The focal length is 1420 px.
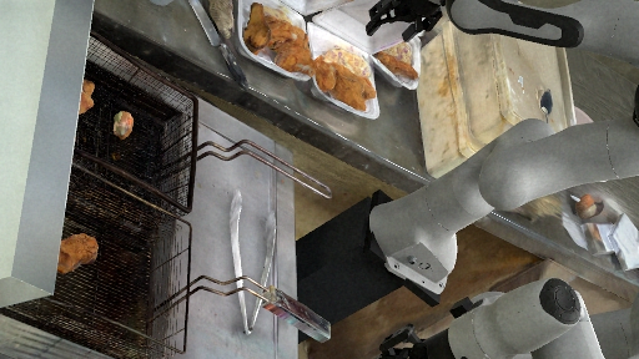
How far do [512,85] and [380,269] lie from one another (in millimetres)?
515

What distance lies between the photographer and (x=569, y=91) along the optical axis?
10.462 feet

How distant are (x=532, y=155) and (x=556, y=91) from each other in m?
0.624

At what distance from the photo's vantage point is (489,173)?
2.594 meters

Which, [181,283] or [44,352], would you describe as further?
[181,283]

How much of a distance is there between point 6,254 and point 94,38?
0.596 metres

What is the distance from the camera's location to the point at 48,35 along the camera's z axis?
2.166m

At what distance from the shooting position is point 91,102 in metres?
2.421

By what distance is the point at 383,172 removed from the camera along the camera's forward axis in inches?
119.78

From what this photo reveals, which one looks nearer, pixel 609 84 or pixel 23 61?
pixel 23 61

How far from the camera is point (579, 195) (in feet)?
11.685

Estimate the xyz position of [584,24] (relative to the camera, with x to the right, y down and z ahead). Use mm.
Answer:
(471, -276, 2518)

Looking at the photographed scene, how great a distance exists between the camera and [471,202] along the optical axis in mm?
2721

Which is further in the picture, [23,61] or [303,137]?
[303,137]

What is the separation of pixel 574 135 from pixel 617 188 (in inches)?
46.50

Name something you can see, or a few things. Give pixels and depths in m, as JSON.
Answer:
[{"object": "black handled kitchen knife", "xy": [236, 69], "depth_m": 2.764}, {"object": "dark wire fryer basket", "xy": [122, 54], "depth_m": 2.440}, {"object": "fried chicken", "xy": [368, 89], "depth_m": 2.982}, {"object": "cream plastic storage box", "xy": [432, 124], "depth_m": 3.138}]

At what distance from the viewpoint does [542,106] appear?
310.9 cm

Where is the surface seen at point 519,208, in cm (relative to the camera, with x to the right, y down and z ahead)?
(47.0, 6.9, 332.1)
